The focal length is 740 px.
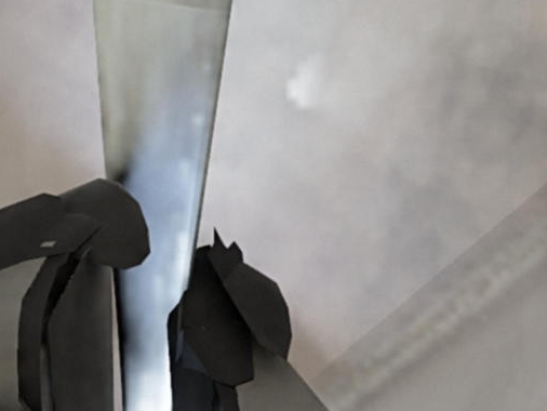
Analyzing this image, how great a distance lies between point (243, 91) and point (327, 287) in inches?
3.01

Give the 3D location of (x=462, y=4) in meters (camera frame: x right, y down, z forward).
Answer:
(0.054, -0.058, 0.228)

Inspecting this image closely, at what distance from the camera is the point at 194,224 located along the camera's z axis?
0.11 metres

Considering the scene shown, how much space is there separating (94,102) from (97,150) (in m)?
0.02

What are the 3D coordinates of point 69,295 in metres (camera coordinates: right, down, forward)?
(-0.024, 0.011, 0.084)

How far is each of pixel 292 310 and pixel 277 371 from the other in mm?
174

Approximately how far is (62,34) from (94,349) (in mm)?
178

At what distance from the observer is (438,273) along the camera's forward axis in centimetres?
26.2

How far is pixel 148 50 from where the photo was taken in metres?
0.10

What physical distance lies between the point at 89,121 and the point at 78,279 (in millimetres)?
186

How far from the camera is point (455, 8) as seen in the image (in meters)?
0.23

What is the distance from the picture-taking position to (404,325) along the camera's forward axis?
0.27 meters

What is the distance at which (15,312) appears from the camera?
0.257ft

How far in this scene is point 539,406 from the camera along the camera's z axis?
0.21m

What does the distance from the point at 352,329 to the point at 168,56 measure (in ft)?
0.64

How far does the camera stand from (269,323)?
0.10 meters

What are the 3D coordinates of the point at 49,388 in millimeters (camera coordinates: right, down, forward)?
(-27, 23, 88)

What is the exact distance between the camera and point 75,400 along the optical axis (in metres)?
0.10
